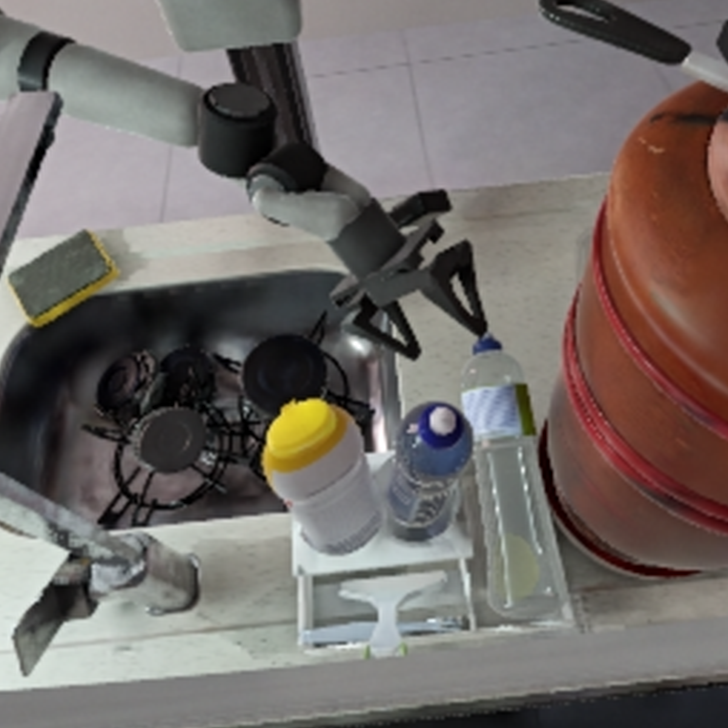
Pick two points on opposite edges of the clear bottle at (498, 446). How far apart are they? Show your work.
Real size ≈ 21.2 cm
Edges: (480, 352), (532, 615)
Size in pixels = sqrt((532 - 480)^2 + (615 - 352)^2) = 268 px
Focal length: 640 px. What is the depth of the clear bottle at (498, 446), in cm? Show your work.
Distance from the camera = focal length * real size / size in pixels = 640 * 21.2 / 268 = 50.6 cm
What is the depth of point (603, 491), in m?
0.428
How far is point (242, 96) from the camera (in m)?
0.515
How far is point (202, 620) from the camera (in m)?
0.569
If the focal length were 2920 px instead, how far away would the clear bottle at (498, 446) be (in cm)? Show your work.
Distance from the camera = focal length * real size / size in pixels = 2920 * 21.2 / 268 = 231.0 cm
